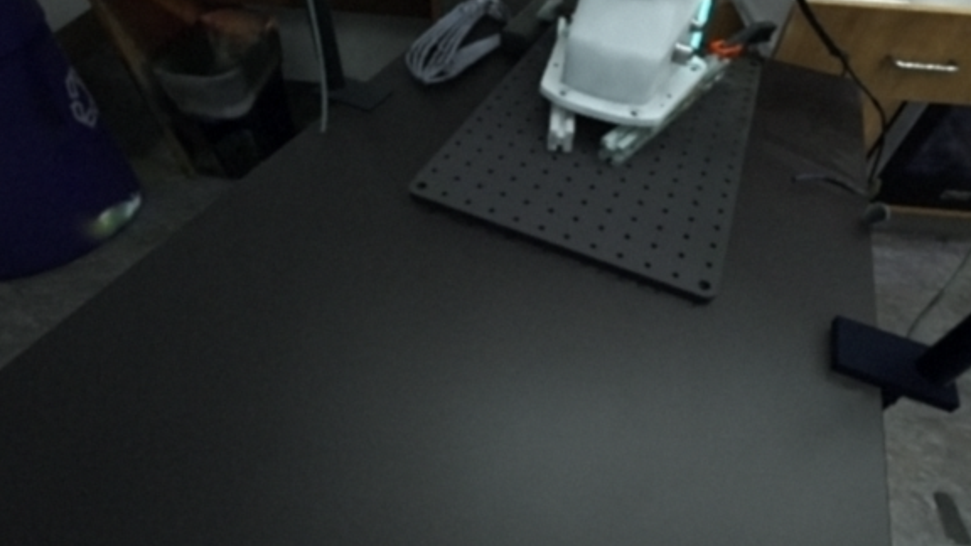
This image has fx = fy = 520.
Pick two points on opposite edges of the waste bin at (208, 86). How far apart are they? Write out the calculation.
Real span ≈ 34.5 cm
Opposite edges: (190, 119), (282, 52)
Apparent span = √((282 − 190)² + (119 − 52)²) = 114 px
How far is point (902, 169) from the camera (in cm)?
140.1
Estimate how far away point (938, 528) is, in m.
1.051
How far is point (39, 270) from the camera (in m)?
1.327
